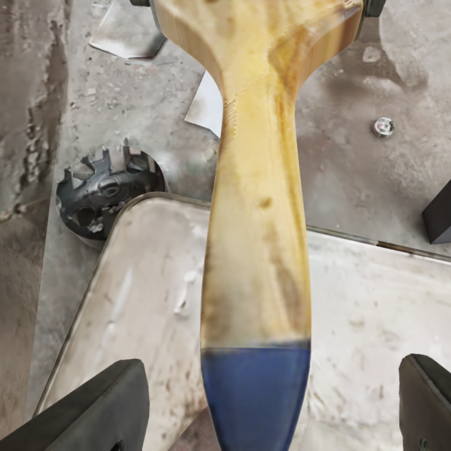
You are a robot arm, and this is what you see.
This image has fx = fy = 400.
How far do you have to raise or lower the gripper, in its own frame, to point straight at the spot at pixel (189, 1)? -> 0.073 m up
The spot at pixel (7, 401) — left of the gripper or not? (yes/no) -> Yes
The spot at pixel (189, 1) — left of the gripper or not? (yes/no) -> Yes
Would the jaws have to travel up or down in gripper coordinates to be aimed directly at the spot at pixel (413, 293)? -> Down
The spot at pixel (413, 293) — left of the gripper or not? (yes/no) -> No
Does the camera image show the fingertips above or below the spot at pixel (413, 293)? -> Below
